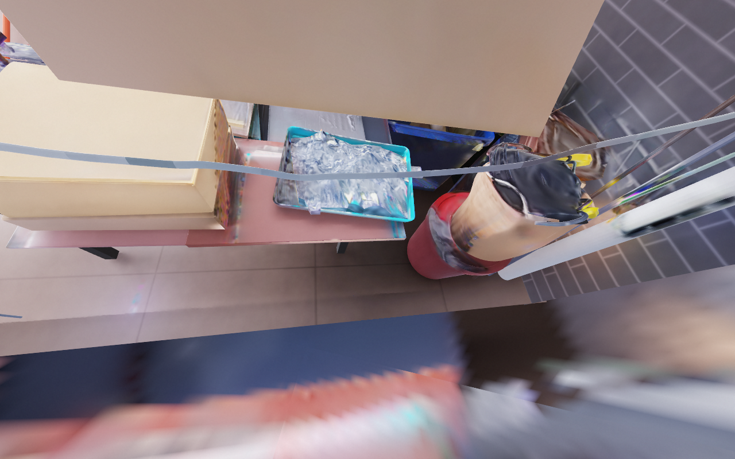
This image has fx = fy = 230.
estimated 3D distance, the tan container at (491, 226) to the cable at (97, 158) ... 76.5 cm.
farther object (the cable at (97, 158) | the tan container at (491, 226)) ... The tan container.
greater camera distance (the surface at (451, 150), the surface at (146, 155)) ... The surface at (451, 150).
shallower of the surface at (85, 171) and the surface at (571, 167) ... The surface at (85, 171).
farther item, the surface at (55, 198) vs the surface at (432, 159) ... The surface at (432, 159).
